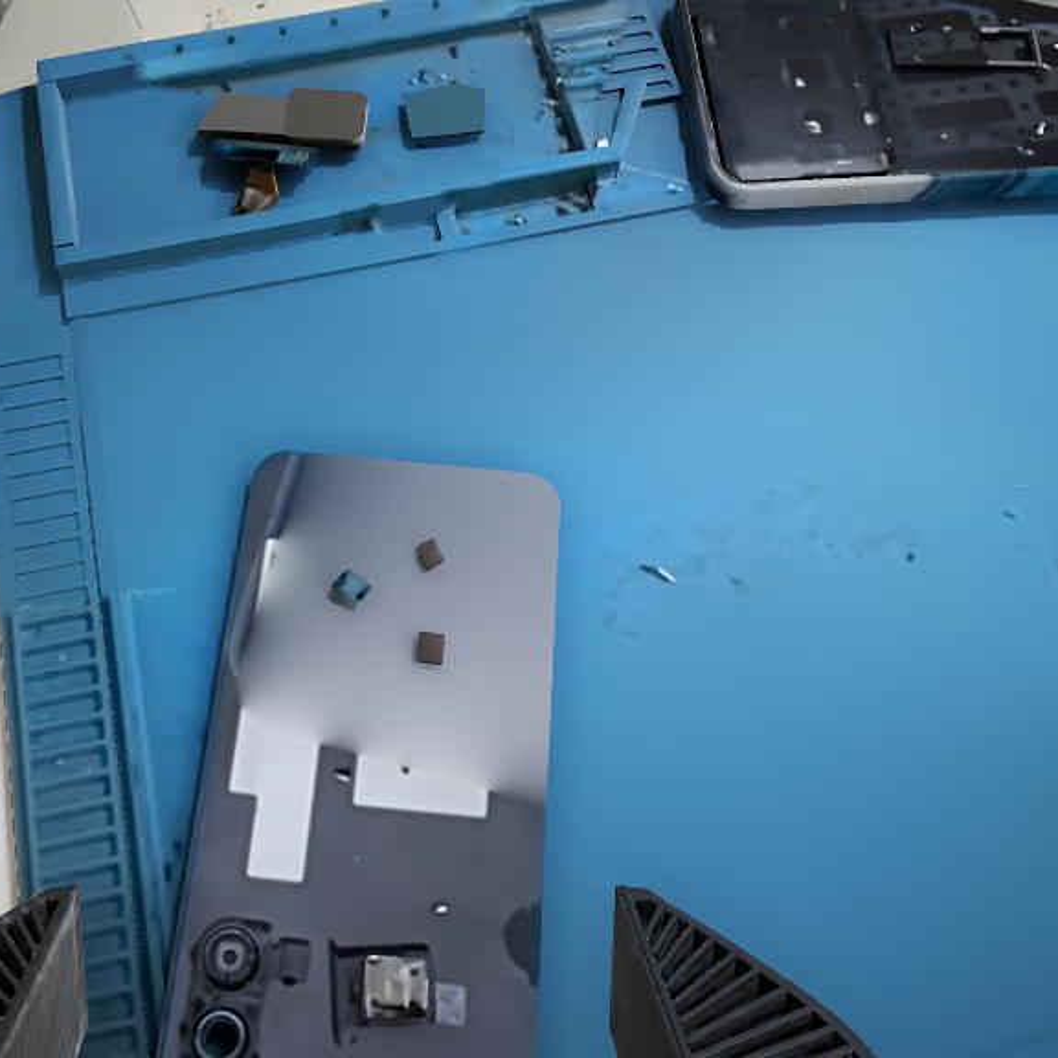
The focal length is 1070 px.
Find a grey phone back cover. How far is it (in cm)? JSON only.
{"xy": [403, 809], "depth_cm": 22.2}
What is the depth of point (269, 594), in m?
0.241
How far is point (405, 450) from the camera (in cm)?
25.8
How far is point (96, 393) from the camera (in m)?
0.264
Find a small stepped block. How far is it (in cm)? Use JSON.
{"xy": [272, 116], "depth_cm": 28.9}
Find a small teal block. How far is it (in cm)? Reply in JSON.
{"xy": [452, 120], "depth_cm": 29.2}
